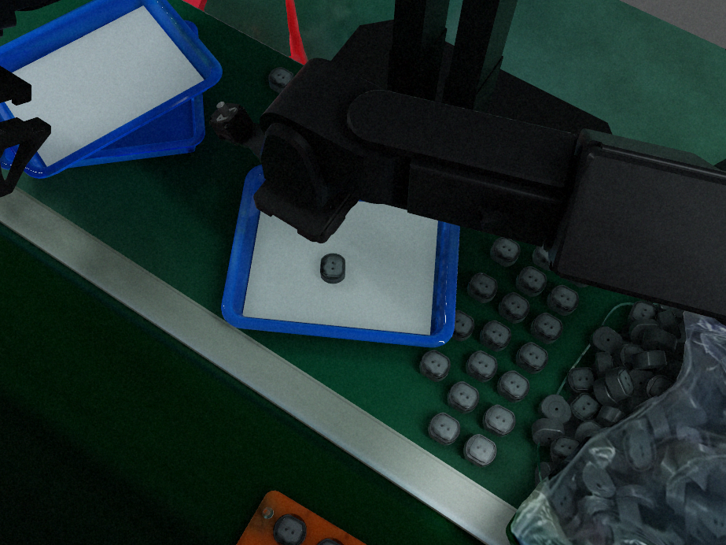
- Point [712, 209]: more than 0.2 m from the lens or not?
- yes
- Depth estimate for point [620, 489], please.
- 0.568 m
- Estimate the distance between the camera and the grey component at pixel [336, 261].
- 0.680 m
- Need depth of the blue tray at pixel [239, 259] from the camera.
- 0.674 m
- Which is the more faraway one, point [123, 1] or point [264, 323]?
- point [123, 1]
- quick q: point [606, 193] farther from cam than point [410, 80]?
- no
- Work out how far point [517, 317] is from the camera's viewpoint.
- 0.665 m
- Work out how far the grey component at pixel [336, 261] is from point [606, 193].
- 0.317 m
